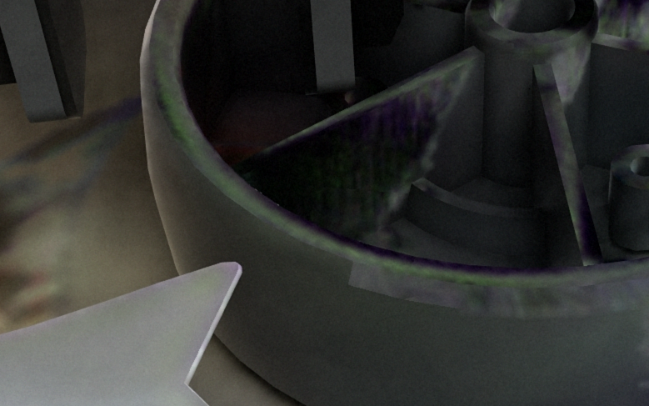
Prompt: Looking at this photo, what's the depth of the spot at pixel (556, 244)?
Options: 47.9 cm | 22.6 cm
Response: 22.6 cm

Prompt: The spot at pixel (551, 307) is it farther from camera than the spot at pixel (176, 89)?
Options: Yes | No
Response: No

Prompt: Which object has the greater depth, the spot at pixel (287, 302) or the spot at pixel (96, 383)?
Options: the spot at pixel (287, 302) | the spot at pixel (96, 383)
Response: the spot at pixel (287, 302)

